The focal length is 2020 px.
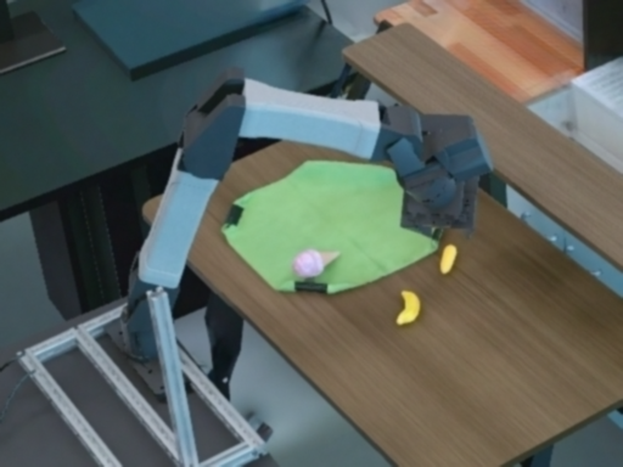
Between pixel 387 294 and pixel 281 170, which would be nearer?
pixel 387 294

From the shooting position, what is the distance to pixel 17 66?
3576 millimetres

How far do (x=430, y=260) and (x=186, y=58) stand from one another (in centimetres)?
82.1

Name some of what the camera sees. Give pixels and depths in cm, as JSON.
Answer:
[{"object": "yellow banana", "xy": [414, 300], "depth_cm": 281.6}, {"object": "yellow corn", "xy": [447, 257], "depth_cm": 288.9}, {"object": "toy ice cream cone", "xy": [302, 265], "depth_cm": 287.4}]

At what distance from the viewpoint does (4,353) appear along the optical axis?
2904 mm

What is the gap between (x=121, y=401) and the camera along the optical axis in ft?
9.179

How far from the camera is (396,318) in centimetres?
282.1

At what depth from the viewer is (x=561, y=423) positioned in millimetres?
2623

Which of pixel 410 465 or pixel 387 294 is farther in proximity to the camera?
pixel 387 294

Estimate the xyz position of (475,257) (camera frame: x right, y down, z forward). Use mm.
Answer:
(236, 34, 2910)

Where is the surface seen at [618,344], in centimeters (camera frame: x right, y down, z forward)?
(41.6, 15.1, 273.2)

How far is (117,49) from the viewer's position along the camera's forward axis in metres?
3.549

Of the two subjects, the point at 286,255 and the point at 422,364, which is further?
the point at 286,255

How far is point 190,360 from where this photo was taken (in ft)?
9.240

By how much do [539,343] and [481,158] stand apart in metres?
0.282

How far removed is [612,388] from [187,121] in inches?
26.04

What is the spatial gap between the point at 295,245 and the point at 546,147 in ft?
1.297

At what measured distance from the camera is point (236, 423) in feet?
8.869
